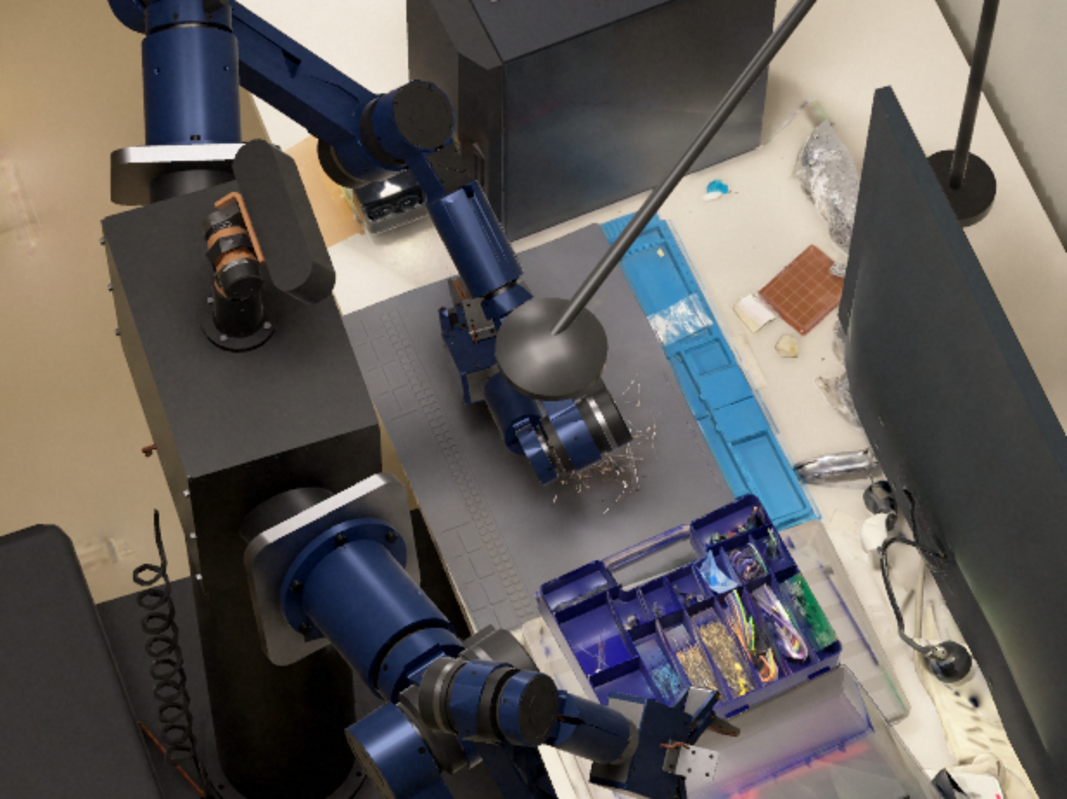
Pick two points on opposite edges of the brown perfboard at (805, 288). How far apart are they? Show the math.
True size ≈ 7.2 cm
Opposite edges: (785, 266), (828, 313)
Apparent size = √((828 − 785)² + (313 − 266)²) = 64 px
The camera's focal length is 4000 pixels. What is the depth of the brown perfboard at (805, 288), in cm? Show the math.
Depth = focal length × true size ÷ apparent size = 4000 × 7.2 ÷ 64 = 450.0 cm
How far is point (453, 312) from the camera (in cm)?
424.0
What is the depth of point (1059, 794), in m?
3.900
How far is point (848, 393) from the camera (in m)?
4.203
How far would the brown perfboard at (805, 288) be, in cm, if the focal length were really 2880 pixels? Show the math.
Depth = focal length × true size ÷ apparent size = 2880 × 7.2 ÷ 64 = 324.0 cm
